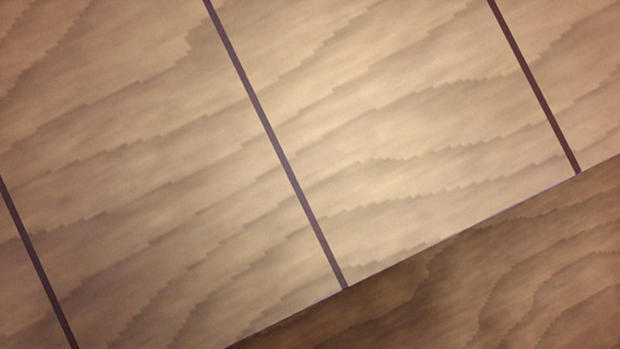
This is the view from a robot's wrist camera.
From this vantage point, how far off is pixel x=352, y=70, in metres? about 0.079 metres
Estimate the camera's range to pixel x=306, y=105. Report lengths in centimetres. about 7.8 centimetres
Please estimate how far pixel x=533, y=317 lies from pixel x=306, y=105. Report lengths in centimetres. about 6.8 centimetres
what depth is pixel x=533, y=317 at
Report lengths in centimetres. about 12.2 centimetres
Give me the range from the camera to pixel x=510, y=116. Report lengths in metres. about 0.079 metres
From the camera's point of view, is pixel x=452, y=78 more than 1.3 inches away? yes
